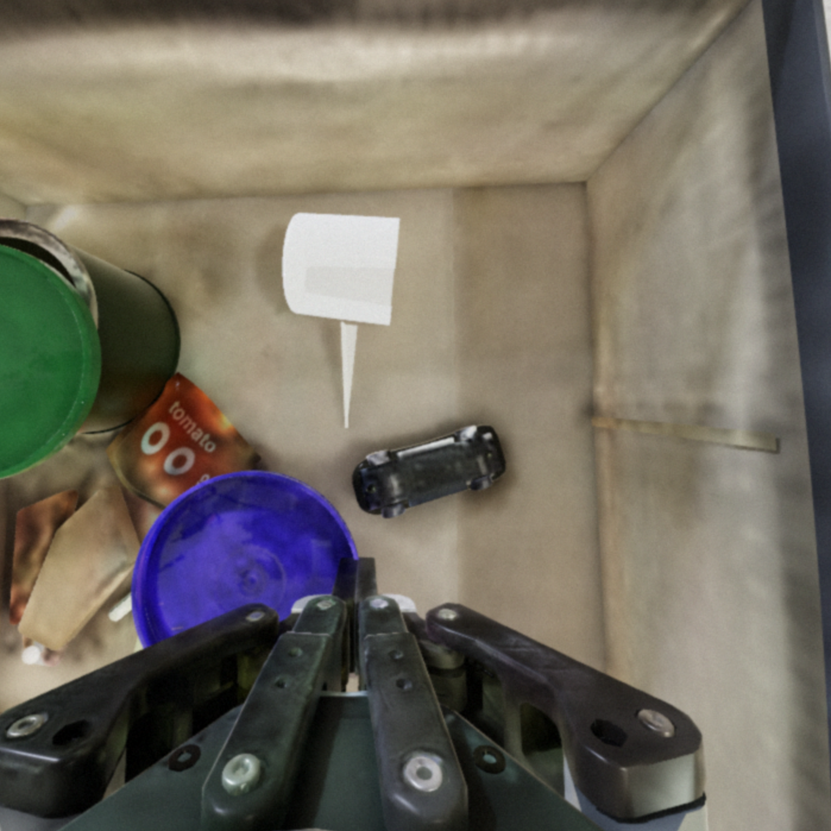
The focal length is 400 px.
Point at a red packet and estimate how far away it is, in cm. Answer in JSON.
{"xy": [191, 439], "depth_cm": 20.2}
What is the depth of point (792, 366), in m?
0.105
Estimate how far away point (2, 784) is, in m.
0.065
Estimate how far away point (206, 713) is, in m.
0.100
